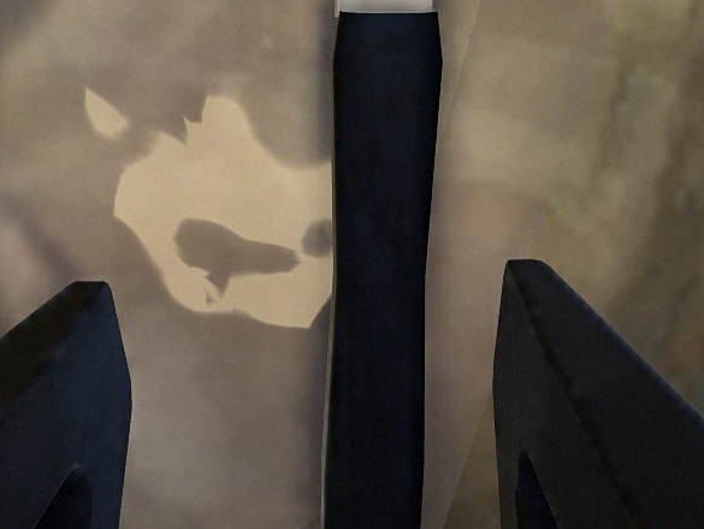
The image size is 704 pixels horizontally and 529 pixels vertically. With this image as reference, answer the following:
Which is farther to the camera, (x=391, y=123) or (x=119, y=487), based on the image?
(x=391, y=123)

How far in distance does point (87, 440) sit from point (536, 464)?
3.4cm

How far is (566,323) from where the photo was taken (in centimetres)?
6.6

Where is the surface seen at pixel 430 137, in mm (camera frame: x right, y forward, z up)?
(11, 149, 18)

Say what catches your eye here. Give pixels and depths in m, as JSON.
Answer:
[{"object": "black handled knife", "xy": [361, 472], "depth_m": 0.167}]

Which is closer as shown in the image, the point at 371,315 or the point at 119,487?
the point at 119,487

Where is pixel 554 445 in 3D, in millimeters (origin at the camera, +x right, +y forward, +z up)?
(12, 61, -11)

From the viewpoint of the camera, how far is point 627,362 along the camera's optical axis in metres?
0.061

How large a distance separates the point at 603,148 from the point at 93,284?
100 millimetres

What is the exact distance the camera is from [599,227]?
0.163 m

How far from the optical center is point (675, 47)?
0.499 ft

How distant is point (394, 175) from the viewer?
0.149 meters

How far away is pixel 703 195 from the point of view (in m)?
0.157

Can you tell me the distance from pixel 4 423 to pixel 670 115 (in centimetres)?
12.1

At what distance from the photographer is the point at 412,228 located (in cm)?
15.3

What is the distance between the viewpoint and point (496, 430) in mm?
86

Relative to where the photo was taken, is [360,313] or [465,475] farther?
[465,475]
